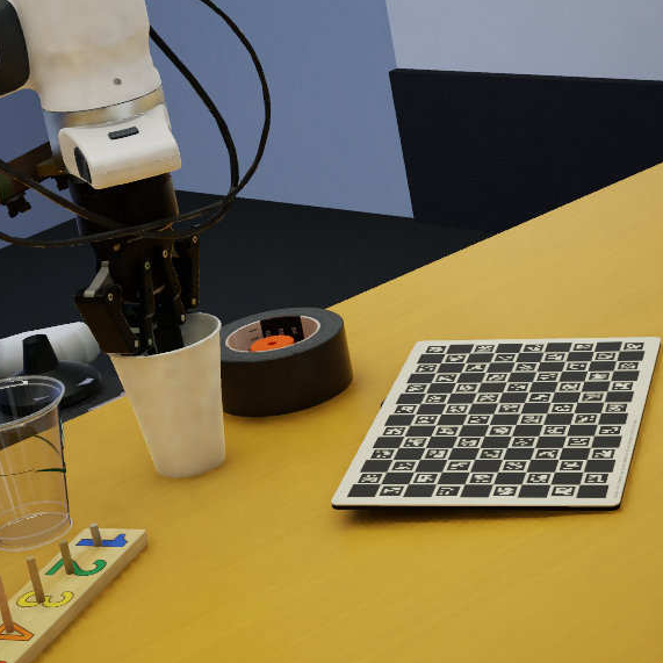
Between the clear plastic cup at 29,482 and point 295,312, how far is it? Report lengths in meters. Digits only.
0.33
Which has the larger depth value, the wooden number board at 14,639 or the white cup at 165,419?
white cup
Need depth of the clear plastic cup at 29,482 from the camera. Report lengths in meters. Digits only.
1.45
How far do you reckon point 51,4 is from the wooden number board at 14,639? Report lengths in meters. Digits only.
0.43
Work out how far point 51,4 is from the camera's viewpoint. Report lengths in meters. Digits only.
1.41
